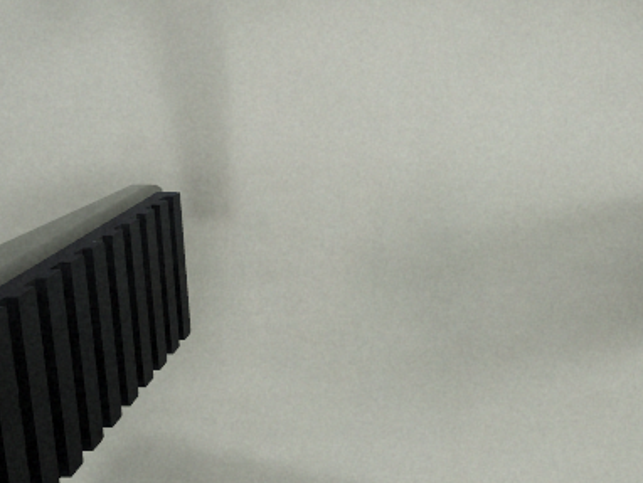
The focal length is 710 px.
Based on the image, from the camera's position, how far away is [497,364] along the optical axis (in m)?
0.112

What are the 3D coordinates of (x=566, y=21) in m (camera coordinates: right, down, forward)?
(0.036, -0.032, 0.098)

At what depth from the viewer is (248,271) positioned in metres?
0.124

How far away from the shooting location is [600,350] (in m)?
0.105

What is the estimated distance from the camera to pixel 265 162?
12.0 cm

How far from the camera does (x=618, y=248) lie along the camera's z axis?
102mm

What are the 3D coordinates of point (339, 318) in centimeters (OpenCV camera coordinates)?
(0.3, 1.2, 12.0)

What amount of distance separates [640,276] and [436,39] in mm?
47

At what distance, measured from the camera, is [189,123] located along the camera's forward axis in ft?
0.404

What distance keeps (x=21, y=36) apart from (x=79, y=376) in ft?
0.256

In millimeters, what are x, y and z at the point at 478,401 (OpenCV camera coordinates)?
(25, 25, 114)

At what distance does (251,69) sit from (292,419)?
0.059m

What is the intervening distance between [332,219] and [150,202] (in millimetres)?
32

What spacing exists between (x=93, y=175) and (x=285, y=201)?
0.035 m

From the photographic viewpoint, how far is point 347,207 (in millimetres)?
116

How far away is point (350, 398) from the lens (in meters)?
0.121

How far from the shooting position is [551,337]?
0.108m

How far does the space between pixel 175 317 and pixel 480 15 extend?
61 millimetres
